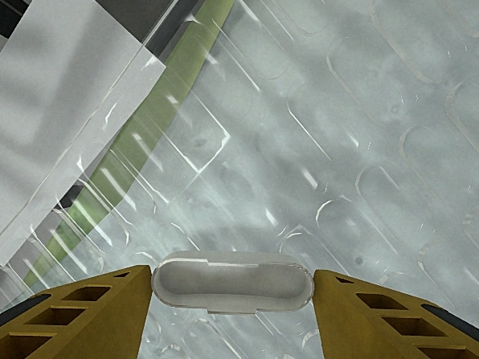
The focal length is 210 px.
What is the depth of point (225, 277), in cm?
9.8
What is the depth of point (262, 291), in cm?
9.8
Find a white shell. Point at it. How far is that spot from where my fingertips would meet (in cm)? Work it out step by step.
Where the fingertips would meet: at (231, 275), depth ≈ 9.4 cm
White shell: at (232, 281), depth ≈ 9.9 cm
Ahead = object depth − fingertip depth = 9.9 − 9.4 = 0.5 cm
Right of the fingertips ≈ 0.1 cm
Down from the fingertips ≈ 0.5 cm
Straight-line distance = √(ahead² + right² + down²) = √(0.5² + 0.1² + 0.5²) = 0.7 cm
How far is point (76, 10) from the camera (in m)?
0.157
